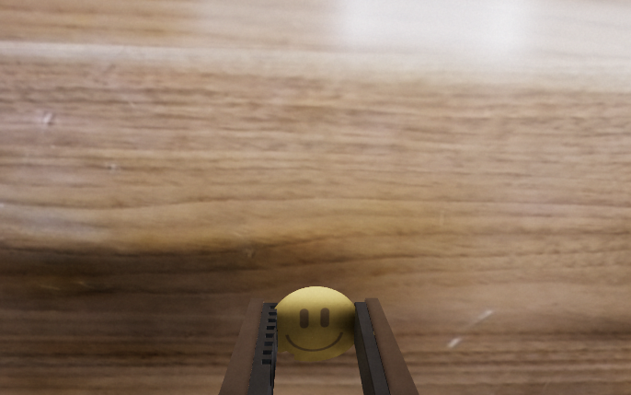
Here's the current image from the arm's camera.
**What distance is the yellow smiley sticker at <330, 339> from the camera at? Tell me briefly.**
15.1 centimetres.

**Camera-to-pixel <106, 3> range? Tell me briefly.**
I'd say 19.7 centimetres.

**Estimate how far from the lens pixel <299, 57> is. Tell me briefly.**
Looks like 20.3 centimetres.

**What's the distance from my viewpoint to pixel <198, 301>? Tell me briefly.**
About 22.5 centimetres from the camera.

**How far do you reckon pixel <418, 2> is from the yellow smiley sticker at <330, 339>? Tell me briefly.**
12.4 centimetres

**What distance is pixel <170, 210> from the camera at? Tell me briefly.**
About 21.6 centimetres.

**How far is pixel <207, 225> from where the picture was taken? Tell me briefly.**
Depth: 21.7 centimetres.

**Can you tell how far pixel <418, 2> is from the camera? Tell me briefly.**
Around 20.0 centimetres.

